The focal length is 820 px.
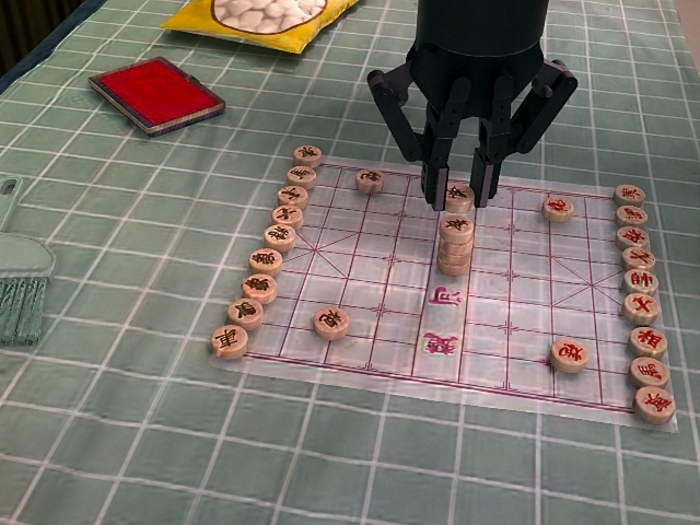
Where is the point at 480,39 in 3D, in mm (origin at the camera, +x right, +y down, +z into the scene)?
(73, -124, 455)

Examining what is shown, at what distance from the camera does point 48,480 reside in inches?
18.65

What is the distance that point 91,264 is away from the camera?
24.50 inches

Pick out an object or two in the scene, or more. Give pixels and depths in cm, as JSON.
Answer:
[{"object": "xiangqi soldier", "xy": [461, 200], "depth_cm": 56.1}, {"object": "xiangqi cannon", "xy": [566, 353], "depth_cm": 54.4}, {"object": "xiangqi chariot", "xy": [230, 335], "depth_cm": 55.0}, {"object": "small green brush", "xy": [26, 265], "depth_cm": 60.8}, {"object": "xiangqi general", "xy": [276, 237], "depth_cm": 63.2}, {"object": "red box", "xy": [138, 90], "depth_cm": 80.8}]

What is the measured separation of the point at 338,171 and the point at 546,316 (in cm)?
23.7

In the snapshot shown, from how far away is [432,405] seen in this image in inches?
20.61

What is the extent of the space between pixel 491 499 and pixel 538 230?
26.4cm

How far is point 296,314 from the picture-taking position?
0.584 meters

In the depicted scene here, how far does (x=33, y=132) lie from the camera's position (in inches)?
30.12

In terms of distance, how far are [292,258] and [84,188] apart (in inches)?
7.99

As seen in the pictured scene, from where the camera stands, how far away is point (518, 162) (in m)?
0.745

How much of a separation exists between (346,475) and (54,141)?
17.76 inches

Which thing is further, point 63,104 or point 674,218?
point 63,104

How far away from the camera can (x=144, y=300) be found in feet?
1.945

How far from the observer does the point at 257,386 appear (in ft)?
1.746

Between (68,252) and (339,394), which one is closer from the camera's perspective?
(339,394)

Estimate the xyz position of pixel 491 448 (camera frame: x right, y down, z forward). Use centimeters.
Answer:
(8.6, 11.4, 49.8)

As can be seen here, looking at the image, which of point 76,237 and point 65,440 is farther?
point 76,237
